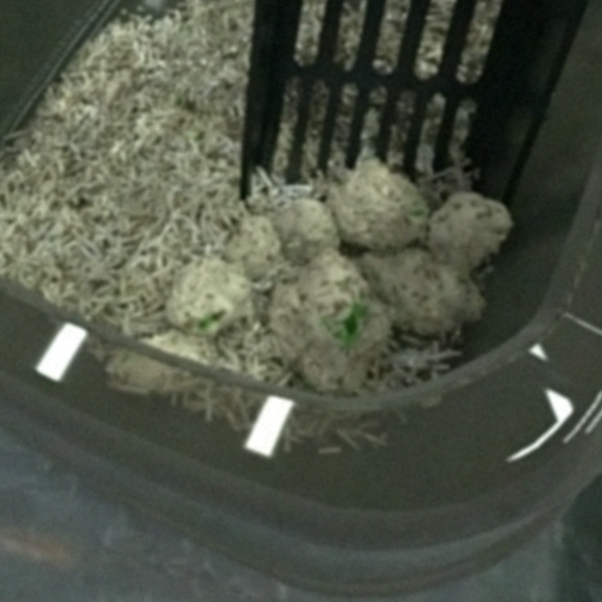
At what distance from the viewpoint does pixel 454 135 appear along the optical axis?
0.540 feet

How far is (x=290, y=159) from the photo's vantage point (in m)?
0.16

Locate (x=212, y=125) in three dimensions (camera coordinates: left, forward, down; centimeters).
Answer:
(4.1, 16.0, -8.3)

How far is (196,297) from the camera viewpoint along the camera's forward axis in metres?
0.12

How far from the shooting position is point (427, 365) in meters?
0.15

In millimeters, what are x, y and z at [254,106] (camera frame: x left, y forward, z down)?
(19, 135, -77)

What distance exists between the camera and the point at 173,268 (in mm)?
143

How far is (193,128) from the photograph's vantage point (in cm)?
16.3

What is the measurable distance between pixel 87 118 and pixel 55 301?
10.0 cm

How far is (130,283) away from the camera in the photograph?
14.0 cm

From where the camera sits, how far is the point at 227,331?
14.2cm

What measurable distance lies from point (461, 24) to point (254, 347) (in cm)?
14.1

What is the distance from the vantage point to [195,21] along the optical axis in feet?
0.59

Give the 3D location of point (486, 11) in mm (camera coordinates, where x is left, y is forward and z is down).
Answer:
(-89, 182, -146)

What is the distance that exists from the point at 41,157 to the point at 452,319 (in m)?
0.18

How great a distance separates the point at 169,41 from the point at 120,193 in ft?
0.32
